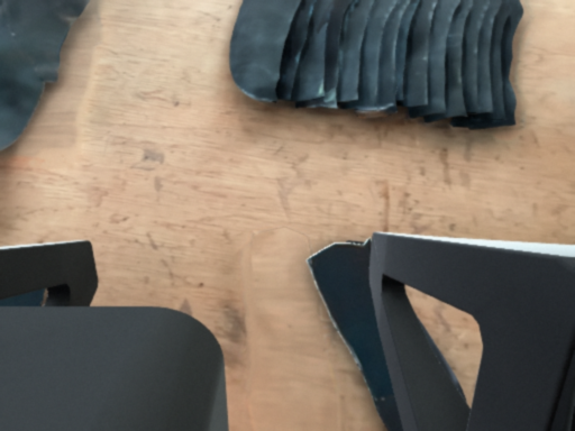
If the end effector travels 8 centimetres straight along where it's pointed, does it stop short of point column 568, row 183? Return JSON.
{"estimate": true}

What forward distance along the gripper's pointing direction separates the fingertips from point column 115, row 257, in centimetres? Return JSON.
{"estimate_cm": 13.2}

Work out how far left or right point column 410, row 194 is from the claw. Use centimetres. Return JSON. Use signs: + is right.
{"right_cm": 9.8}

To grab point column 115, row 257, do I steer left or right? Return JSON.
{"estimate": "left"}

